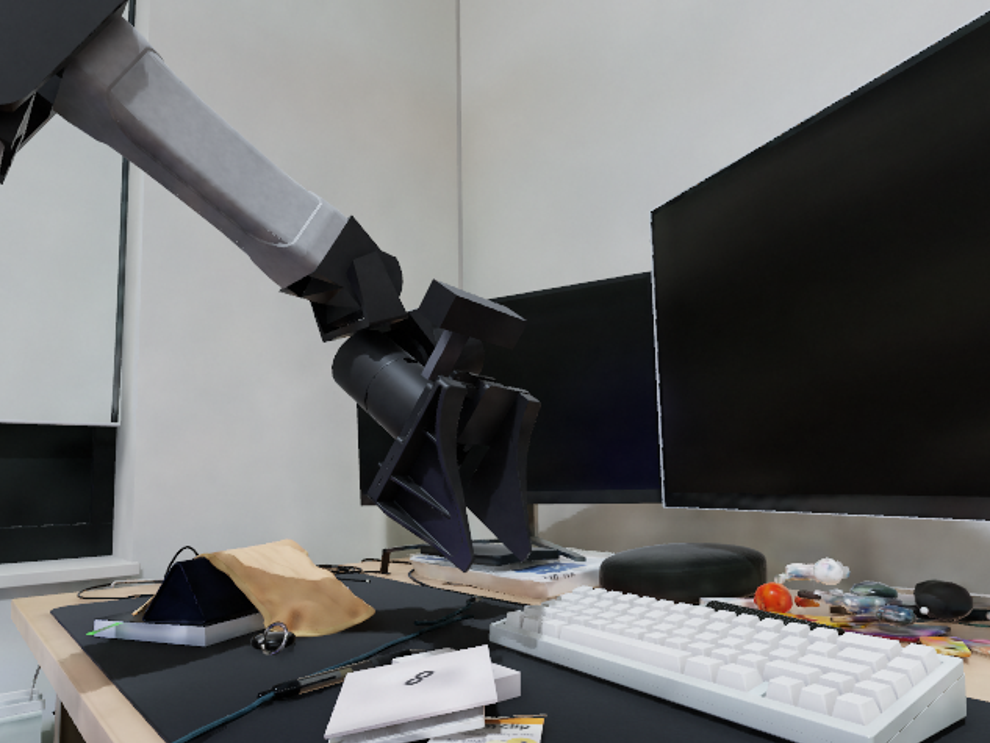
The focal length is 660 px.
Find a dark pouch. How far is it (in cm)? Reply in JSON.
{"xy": [194, 598], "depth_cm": 59.6}
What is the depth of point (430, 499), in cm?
44.2
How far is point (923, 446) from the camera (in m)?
0.560
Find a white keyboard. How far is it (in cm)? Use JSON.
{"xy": [837, 714], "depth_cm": 34.0}
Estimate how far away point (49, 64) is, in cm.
36.8
